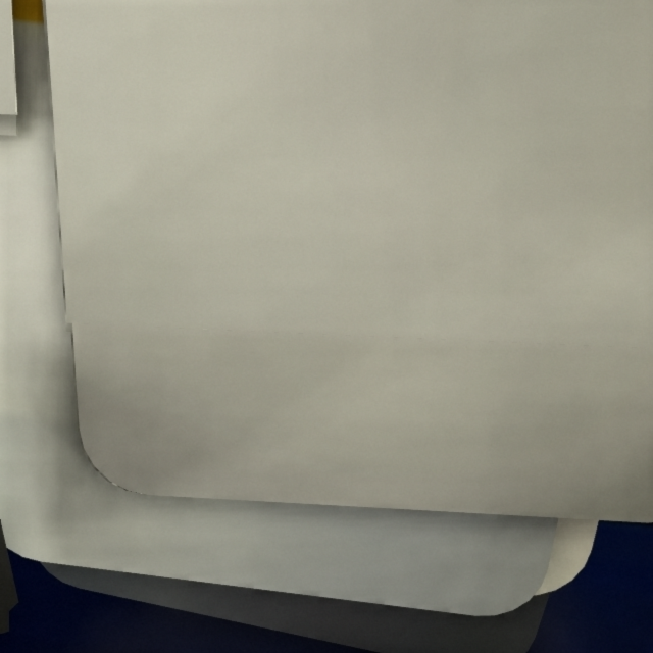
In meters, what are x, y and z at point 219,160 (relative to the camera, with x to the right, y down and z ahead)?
(-0.010, -0.015, 0.066)

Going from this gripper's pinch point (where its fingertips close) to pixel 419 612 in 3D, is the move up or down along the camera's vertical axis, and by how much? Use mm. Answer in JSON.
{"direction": "down", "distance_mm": 18}

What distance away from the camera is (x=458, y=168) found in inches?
2.53

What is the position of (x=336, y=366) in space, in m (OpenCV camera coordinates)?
(0.001, 0.004, 0.070)

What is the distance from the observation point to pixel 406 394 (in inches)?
2.76

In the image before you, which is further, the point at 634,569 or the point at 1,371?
the point at 634,569

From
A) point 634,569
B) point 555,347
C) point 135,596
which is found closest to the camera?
point 555,347

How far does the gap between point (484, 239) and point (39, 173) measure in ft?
0.145

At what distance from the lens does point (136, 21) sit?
2.48 inches

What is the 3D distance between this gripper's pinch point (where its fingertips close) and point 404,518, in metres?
0.014

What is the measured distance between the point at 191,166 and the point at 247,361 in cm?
1.9

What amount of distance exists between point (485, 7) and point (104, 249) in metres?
0.040

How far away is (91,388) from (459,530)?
4.2cm

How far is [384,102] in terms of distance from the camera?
6.3 cm

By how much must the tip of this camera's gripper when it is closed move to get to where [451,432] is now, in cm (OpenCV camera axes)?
(0.8, -0.7, 0.4)

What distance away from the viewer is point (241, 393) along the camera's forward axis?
71 millimetres

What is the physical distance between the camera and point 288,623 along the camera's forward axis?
0.300ft

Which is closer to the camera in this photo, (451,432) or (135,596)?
(451,432)

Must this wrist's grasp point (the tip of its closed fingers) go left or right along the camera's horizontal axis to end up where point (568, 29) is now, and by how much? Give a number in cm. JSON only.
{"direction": "right", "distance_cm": 1.6}

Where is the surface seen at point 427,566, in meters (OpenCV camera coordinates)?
(0.011, 0.027, 0.081)

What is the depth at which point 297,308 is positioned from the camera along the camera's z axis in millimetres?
69

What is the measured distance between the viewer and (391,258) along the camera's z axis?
67 millimetres

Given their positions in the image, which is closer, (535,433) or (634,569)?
(535,433)

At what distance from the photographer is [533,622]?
89mm

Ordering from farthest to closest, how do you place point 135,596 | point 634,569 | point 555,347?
point 634,569 > point 135,596 > point 555,347

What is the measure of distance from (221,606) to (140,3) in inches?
2.74
